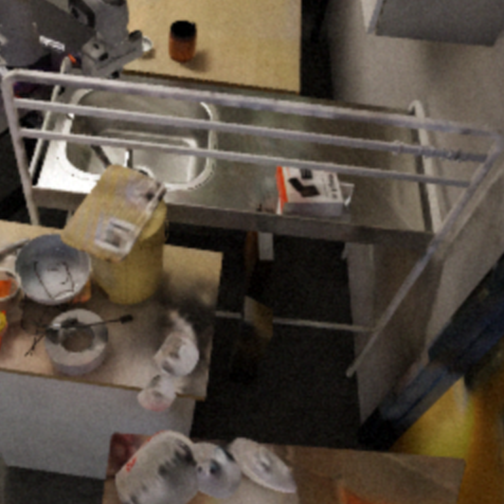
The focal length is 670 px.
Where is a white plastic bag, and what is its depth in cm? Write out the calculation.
Pixel: (146, 486)
Endpoints: (115, 484), (270, 452)
Span in pixels = √((270 − 115)² + (484 − 452)²) = 158 px
Actual span ≈ 33.5 cm
Distance = focal length × actual span / span in pixels = 670 × 33.5 / 158 = 142.1 cm
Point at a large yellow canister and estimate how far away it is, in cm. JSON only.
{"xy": [131, 275], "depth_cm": 154.3}
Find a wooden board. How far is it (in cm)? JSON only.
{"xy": [118, 188], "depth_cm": 150.0}
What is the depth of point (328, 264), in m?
2.88
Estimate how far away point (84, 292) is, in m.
1.65
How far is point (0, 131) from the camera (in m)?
2.06
